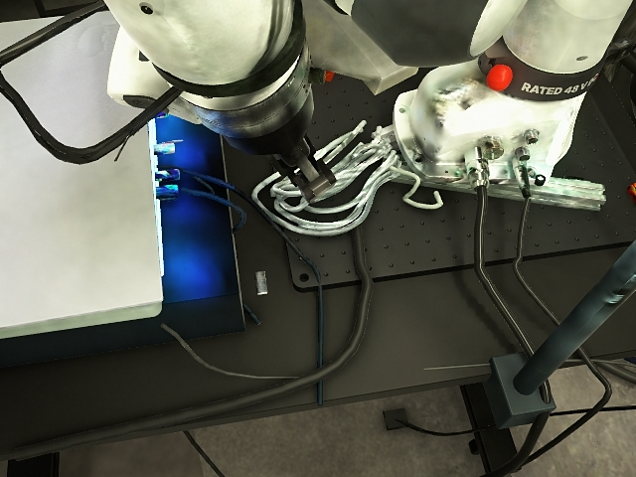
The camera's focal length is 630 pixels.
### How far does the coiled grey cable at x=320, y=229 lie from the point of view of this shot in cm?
Roughly 73.5 cm.

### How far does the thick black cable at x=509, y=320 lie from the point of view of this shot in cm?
Roughly 66.5 cm.

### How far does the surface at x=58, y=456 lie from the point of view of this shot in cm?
Roughly 125.0 cm.

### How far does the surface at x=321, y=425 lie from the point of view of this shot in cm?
Roughly 137.8 cm.

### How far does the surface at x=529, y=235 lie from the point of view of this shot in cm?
Roughly 75.4 cm.

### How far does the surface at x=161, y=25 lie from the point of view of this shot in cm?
Roughly 27.6 cm.

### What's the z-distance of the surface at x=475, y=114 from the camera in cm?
Roughly 69.5 cm.

